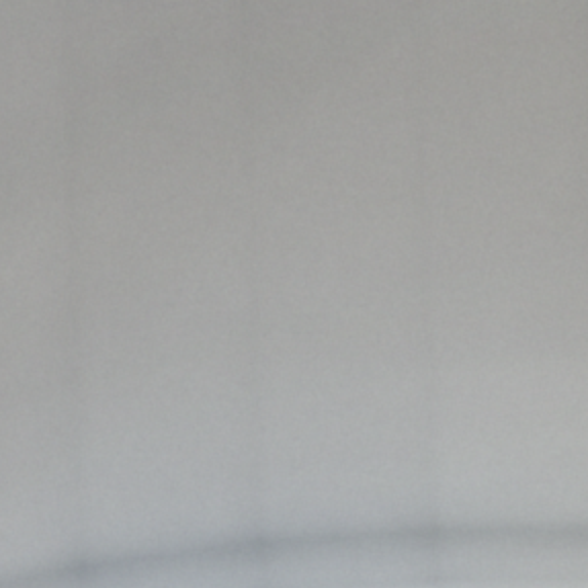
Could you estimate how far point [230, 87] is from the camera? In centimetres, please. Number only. 13.3
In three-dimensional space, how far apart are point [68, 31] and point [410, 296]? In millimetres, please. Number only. 40
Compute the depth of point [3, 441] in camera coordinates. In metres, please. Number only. 0.126
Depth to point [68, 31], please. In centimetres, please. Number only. 12.7
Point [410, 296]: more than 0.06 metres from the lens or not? yes
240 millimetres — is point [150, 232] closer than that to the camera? yes
